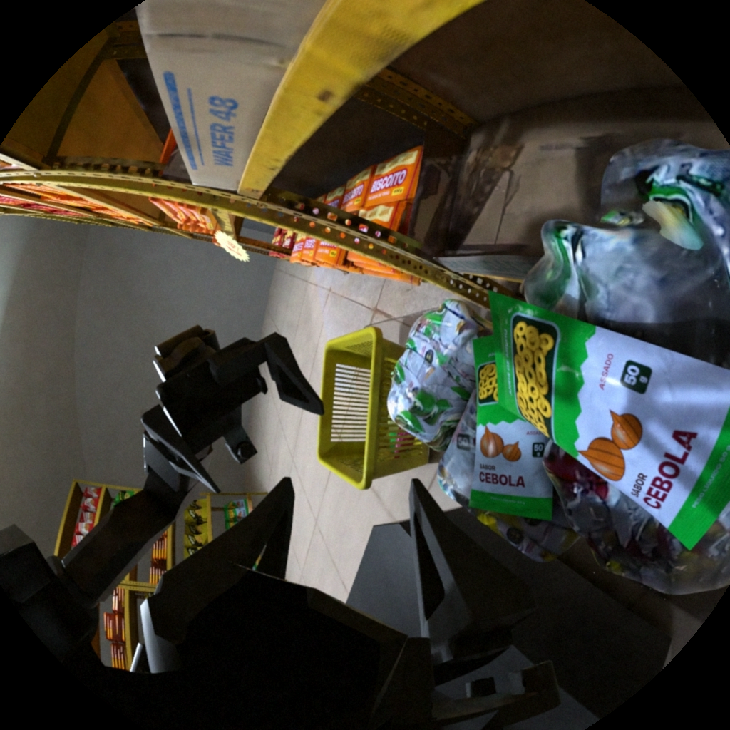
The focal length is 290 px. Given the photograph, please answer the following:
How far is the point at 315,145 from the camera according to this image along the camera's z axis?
72.6 centimetres

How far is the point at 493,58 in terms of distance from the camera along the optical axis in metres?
0.211

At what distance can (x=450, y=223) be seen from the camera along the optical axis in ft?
1.426

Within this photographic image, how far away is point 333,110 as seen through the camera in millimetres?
103

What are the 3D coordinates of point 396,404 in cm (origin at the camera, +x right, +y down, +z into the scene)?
(6.2, 7.7, 56.7)

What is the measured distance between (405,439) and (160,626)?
0.749 m

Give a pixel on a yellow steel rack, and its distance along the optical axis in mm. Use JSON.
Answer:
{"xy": [366, 235], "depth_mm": 375}

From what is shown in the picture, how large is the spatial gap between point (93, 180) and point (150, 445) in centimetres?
42.0

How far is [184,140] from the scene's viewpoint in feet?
0.486

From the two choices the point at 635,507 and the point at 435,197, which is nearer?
the point at 635,507

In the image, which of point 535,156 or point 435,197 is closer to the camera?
point 535,156

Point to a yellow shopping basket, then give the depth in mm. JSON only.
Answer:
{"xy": [377, 349], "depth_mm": 616}

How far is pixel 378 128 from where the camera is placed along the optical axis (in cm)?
56.0

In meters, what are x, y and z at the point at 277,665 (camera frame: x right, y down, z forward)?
(-0.008, 0.026, 0.015)

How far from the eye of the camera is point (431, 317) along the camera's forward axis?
1.744 feet

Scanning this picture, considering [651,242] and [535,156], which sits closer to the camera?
[651,242]

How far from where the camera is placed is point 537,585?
287 millimetres

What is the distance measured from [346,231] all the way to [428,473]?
611 mm

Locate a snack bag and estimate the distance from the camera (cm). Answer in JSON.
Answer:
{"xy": [573, 389], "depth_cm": 14.7}

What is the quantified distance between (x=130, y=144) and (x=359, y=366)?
3.209ft
